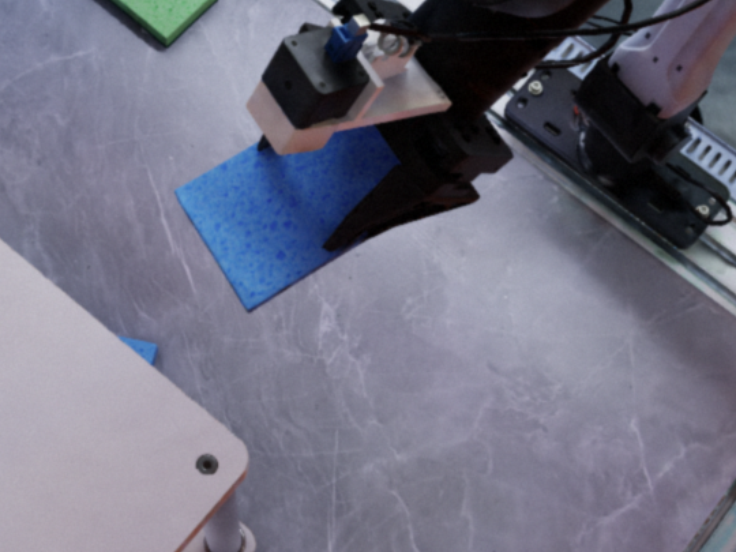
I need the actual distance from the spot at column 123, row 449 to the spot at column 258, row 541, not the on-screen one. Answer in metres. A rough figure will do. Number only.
0.35
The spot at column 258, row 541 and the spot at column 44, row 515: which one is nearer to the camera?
spot at column 44, row 515
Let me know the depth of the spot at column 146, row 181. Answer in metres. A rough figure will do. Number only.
1.04
